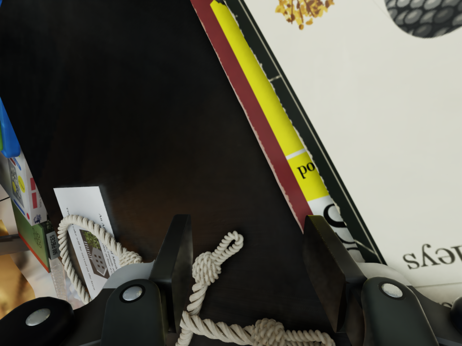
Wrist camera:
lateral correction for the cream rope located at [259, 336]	Right
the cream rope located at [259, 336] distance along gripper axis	0.021 m
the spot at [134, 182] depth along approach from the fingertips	0.114 m
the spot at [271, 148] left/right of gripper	Right
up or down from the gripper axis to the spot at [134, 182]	Down
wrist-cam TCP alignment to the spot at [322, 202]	0.034 m right, 0.010 m up
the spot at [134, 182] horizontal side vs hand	Left
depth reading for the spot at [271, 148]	0.120 m
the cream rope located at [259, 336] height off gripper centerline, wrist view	0.091 m down
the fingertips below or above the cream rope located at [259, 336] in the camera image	Above
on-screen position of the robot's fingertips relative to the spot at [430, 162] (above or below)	Below
